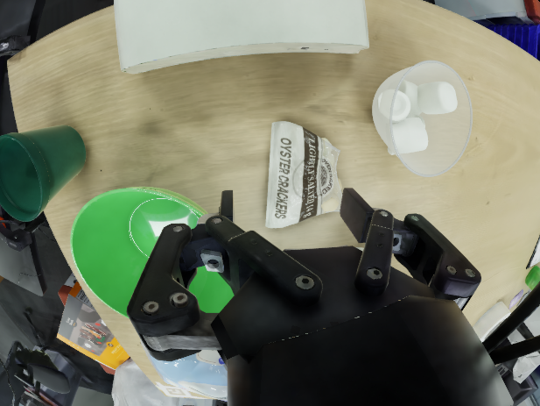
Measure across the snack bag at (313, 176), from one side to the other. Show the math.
Physical size ≈ 6.2 cm
Opposite edges: (268, 173), (338, 178)
Size in the image = √((338 - 268)² + (178 - 173)²) = 70 px
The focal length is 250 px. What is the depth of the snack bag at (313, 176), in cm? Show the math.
Depth = focal length × physical size / size in the image = 250 × 6.2 / 70 = 22.1 cm
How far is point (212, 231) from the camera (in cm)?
11.3
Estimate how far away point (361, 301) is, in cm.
7.3
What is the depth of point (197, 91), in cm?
19.2
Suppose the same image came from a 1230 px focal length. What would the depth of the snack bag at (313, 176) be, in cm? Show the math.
Depth = focal length × physical size / size in the image = 1230 × 6.2 / 70 = 108.9 cm
